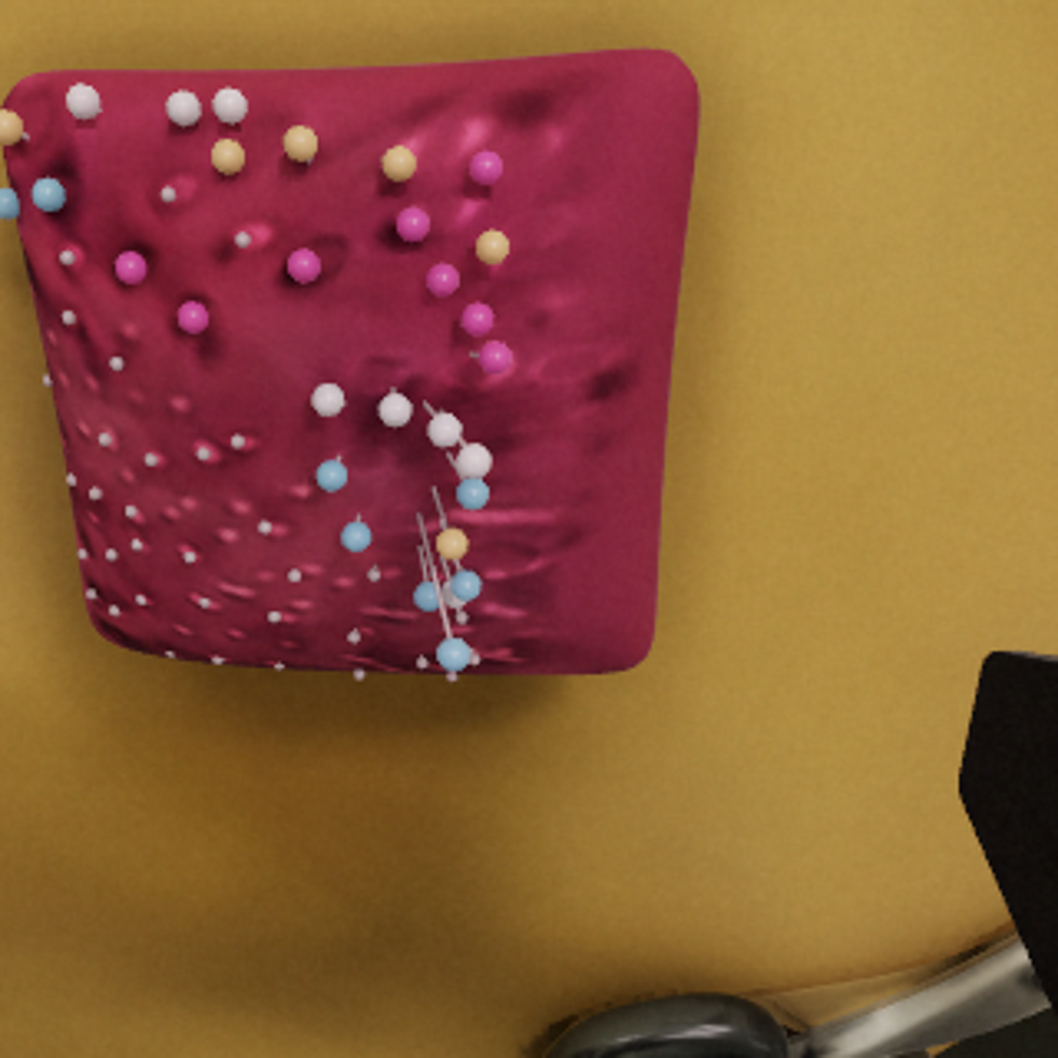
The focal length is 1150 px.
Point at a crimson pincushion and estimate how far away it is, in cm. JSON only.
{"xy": [256, 272], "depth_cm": 12.9}
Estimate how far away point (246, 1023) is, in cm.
26.5
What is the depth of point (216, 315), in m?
0.130
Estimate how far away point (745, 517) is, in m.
0.189
